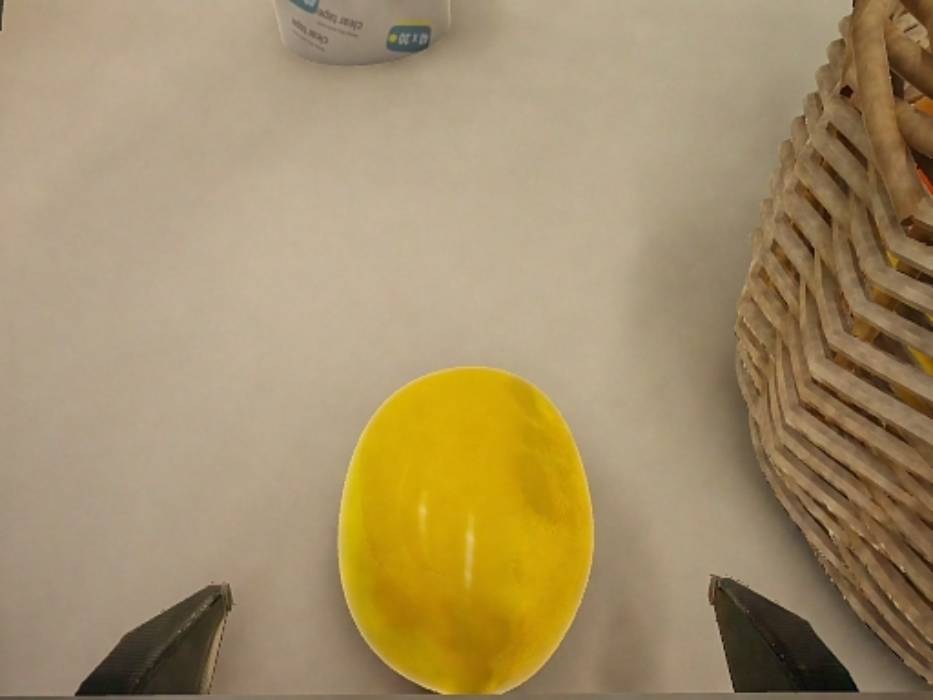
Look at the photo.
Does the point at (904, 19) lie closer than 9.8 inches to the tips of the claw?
yes

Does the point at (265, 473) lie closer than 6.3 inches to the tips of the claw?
yes

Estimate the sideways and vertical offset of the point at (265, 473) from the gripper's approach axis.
left 2.1 inches, down 0.9 inches

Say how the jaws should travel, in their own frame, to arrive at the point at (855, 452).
right 3.0 inches, up 0.5 inches, forward 0.8 inches

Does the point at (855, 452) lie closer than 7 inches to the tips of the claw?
yes

